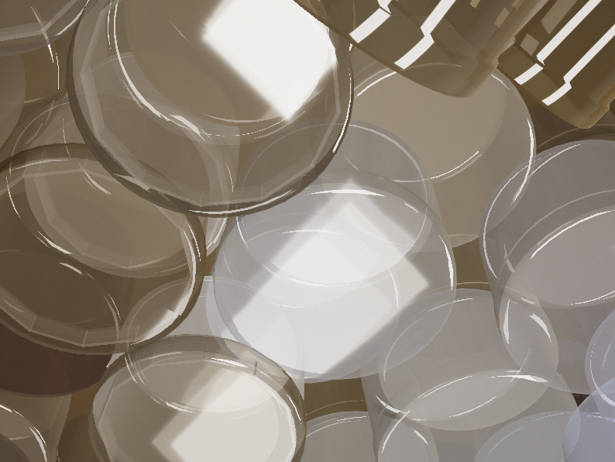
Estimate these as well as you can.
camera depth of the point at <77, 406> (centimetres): 54.7
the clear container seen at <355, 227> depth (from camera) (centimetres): 32.2
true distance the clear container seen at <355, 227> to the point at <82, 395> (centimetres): 29.0
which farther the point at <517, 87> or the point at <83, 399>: point at <83, 399>
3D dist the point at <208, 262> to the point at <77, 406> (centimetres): 13.9
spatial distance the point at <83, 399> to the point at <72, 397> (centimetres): 0.7
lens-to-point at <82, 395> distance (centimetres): 54.3
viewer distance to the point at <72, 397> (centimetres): 54.3
